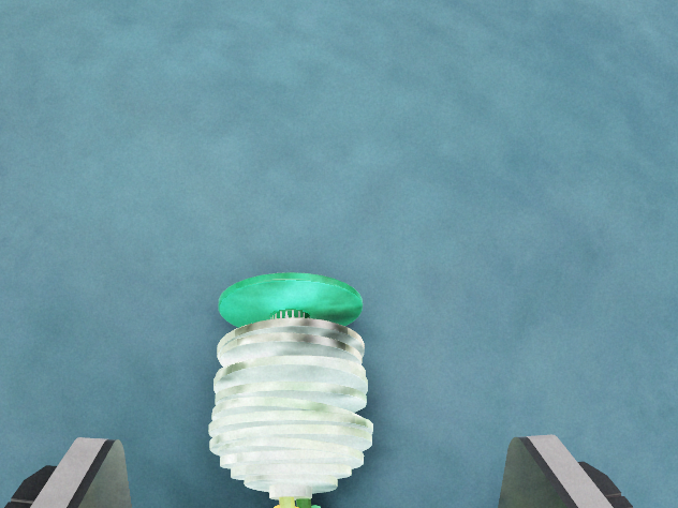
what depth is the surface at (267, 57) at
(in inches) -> 9.1 inches
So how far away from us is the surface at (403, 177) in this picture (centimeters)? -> 20.7 centimeters
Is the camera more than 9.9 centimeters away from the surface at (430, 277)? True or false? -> true
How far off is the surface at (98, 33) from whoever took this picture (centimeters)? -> 23.4 centimeters
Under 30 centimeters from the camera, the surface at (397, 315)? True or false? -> true
